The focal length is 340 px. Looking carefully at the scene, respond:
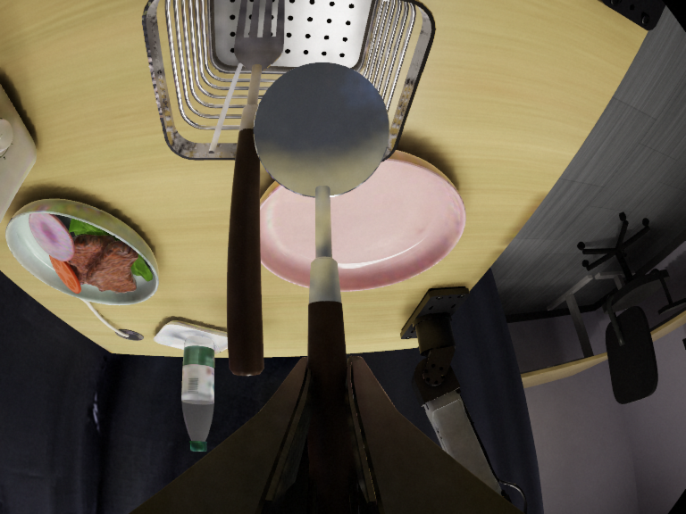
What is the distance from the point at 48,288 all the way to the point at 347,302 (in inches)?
19.83

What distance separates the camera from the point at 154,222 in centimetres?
31.1

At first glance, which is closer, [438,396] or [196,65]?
[196,65]

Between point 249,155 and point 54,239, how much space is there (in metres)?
0.325

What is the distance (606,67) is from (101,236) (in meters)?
0.516

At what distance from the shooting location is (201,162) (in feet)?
0.838

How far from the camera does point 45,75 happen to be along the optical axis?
0.496 feet

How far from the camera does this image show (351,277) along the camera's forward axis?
1.353ft

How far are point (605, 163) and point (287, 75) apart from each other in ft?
5.753

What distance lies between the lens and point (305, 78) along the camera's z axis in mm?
113

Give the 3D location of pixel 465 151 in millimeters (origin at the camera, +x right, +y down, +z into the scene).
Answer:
(107, -92, 270)

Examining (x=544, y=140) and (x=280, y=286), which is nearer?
(x=544, y=140)

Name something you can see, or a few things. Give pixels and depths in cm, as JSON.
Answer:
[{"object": "brown cutlet", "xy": [116, 270], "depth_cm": 32.4}, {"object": "fork", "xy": [245, 279], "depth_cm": 12.1}, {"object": "spoon", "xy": [321, 140], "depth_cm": 11.7}, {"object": "tomato slice", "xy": [62, 274], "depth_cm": 33.4}, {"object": "onion slice", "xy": [52, 242], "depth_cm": 28.3}, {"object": "white square dish", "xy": [174, 328], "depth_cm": 55.4}]

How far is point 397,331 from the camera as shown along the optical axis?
25.85 inches

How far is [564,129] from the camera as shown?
9.72 inches

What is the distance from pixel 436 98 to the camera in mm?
224

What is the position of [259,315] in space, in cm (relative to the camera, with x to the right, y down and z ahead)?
(-3.1, 2.2, 12.3)

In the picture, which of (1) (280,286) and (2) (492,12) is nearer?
(2) (492,12)
